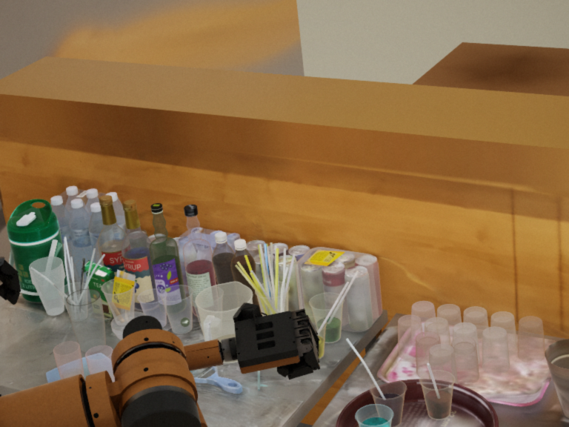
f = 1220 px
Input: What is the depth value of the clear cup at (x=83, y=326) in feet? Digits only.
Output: 9.4
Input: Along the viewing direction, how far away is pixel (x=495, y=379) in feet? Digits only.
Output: 8.6
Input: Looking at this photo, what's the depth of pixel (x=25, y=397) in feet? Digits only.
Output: 6.3
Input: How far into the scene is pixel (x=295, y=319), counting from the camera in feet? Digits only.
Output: 8.0
